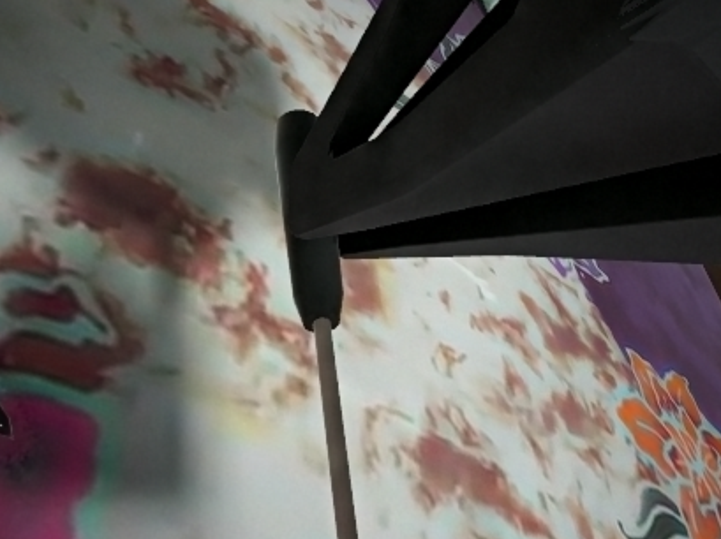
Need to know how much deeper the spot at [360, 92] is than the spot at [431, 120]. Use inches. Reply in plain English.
The gap is 1.0 in.
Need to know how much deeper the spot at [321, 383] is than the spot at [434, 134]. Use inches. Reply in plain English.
The gap is 1.0 in.
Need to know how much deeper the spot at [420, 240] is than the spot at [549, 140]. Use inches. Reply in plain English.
The gap is 1.5 in.
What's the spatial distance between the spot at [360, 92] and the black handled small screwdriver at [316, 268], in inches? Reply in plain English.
Looks like 1.1 in.
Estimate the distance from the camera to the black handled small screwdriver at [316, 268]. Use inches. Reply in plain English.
The camera is 4.5 in from the black handled small screwdriver at [316, 268].
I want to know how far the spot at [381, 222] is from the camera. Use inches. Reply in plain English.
4.0 in or so.
